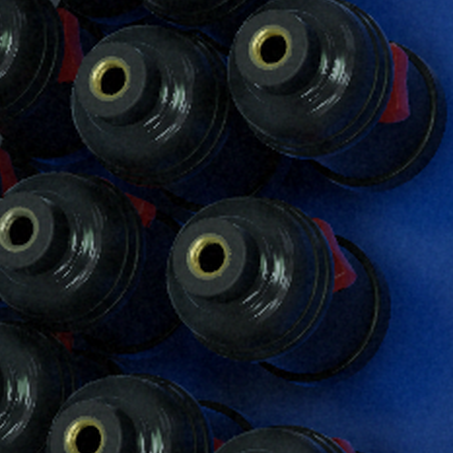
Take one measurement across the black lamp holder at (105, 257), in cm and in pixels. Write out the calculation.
True size ≈ 3.9 cm
Edge pixels: (67, 334), (119, 188)
Apparent size = √((119 - 67)² + (334 - 188)²) = 155 px
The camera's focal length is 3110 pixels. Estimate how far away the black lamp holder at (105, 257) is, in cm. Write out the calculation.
Depth = focal length · true size / apparent size = 3110 · 3.9 / 155 = 78.3 cm
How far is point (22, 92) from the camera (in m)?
0.800
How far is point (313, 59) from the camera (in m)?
0.754
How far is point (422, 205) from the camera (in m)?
0.811
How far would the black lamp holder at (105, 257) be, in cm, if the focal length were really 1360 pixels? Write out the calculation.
Depth = focal length · true size / apparent size = 1360 · 3.9 / 155 = 34.2 cm
